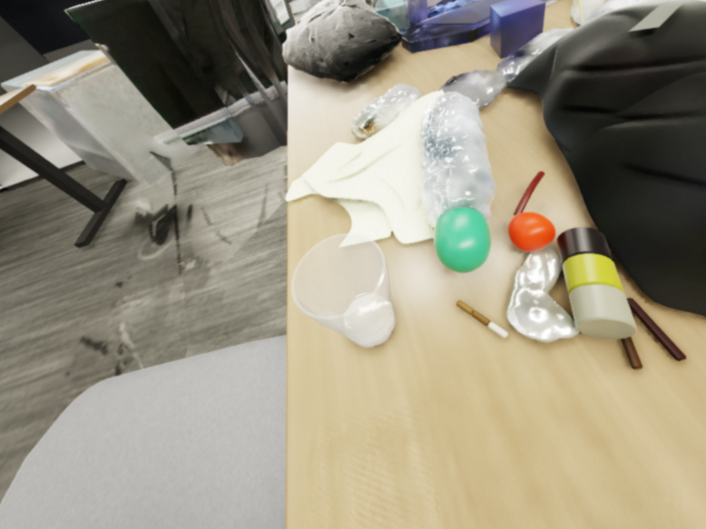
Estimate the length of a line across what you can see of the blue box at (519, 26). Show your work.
Real span ≈ 11.4 cm
Edges: (490, 26), (543, 26)
Span in the image = 543 - 490 = 53 px
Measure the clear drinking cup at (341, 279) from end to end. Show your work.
Real span ≈ 9.6 cm
Edges: (302, 257), (392, 307)
Span in the image = √((392 - 302)² + (307 - 257)²) = 103 px
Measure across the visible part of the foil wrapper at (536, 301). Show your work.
Real span ≈ 9.1 cm
Edges: (526, 258), (547, 342)
Span in the image = √((547 - 526)² + (342 - 258)²) = 87 px
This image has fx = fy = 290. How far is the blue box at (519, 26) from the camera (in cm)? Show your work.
Distance from the camera = focal length × real span / span in the image = 290 × 11.4 / 53 = 62.4 cm
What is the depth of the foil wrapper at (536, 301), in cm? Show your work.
Distance from the camera = focal length × real span / span in the image = 290 × 9.1 / 87 = 30.3 cm
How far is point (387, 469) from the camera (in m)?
0.241
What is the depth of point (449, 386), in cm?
26.9
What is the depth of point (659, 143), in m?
0.307
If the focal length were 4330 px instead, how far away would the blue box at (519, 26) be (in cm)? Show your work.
Distance from the camera = focal length × real span / span in the image = 4330 × 11.4 / 53 = 931.4 cm
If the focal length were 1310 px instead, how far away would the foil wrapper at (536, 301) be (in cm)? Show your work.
Distance from the camera = focal length × real span / span in the image = 1310 × 9.1 / 87 = 137.0 cm
